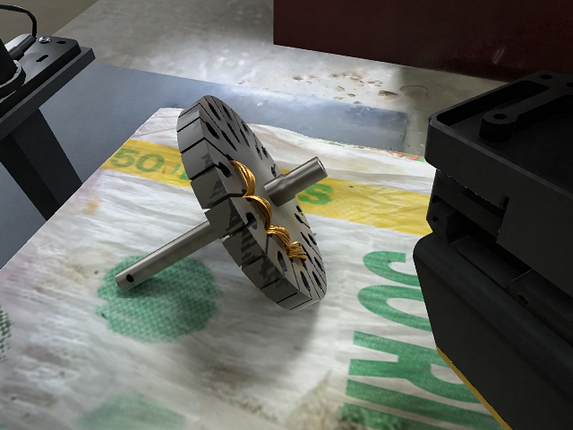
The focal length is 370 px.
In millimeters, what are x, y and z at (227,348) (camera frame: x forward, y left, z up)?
(210, 34, -76)

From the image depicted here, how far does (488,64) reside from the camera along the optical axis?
0.96m

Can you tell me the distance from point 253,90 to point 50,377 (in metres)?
0.84

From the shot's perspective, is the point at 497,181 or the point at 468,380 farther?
the point at 468,380

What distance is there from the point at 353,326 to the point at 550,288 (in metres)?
0.16

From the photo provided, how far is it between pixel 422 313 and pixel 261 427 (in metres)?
0.12

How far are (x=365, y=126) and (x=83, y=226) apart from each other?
0.70m

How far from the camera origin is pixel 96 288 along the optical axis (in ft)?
0.76

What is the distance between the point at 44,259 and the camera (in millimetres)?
244

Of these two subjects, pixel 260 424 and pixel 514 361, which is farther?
pixel 260 424

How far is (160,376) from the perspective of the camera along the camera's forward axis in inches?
7.84

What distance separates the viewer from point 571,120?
7.4cm

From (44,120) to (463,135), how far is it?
43.7cm

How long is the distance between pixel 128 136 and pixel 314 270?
0.73 m

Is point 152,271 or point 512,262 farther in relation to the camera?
point 152,271

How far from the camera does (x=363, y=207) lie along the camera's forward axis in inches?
11.06

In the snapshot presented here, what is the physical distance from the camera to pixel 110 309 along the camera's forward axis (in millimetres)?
223

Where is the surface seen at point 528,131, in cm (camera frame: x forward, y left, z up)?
(7.3, -4.9, 1.7)

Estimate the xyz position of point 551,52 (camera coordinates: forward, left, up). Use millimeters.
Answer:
(899, -650, 399)

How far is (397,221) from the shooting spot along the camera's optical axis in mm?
273

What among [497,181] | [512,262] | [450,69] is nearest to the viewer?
[497,181]

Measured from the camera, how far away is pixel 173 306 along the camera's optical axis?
8.86 inches

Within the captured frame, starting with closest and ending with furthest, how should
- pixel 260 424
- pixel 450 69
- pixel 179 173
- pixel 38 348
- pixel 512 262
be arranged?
pixel 512 262, pixel 260 424, pixel 38 348, pixel 179 173, pixel 450 69
